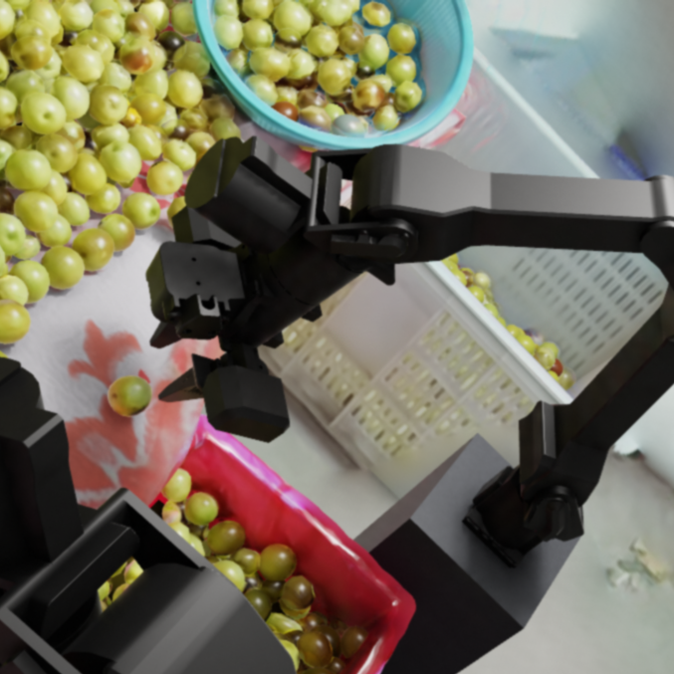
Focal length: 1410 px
Looking at this photo, what's the depth of the round fruit at (129, 390)? (Unit: m)
Close to 1.084 m.
the round fruit at (129, 390), width
(Unit: m)
Approximately 0.033 m.
